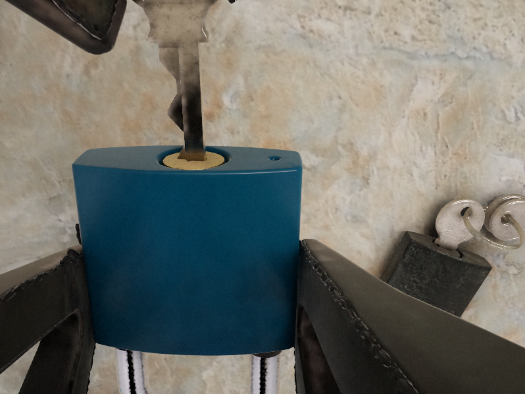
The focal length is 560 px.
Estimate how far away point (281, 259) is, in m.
0.092
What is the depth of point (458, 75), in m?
0.176
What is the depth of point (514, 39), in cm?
17.2
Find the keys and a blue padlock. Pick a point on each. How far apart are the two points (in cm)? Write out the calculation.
Keys: at (503, 215), depth: about 19.2 cm
Blue padlock: at (149, 269), depth: about 9.2 cm
Offset across the image: about 10.7 cm
Depth offset = 19.2 - 9.2 = 10.0 cm
Total distance = sqrt(offset across the image^2 + depth offset^2) = sqrt(10.7^2 + 10.0^2) = 14.6 cm
